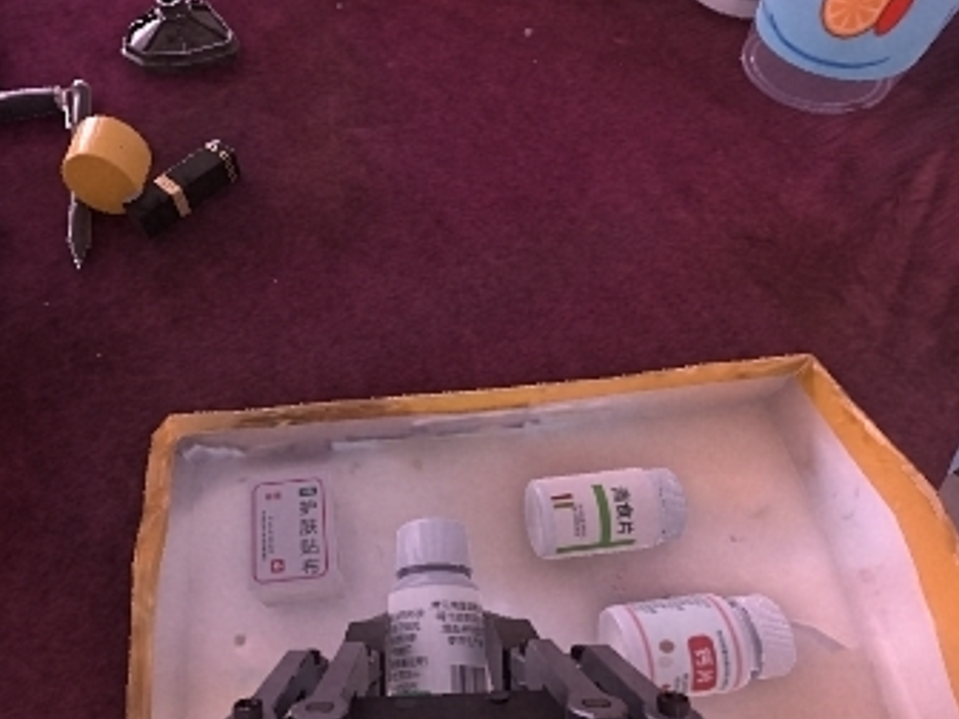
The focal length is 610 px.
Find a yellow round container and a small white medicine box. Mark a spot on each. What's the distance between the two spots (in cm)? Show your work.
Yellow round container: pixel (132, 146), depth ≈ 34.6 cm
Small white medicine box: pixel (303, 572), depth ≈ 23.4 cm
Gap in the image plane ≈ 24.6 cm
Depth gap = 34.6 - 23.4 = 11.2 cm
Straight-line distance = √(gap in the image plane² + depth gap²) = √(24.6² + 11.2²) = 27.0 cm
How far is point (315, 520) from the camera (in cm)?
24.3
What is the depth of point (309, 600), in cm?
26.0
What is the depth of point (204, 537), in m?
0.276
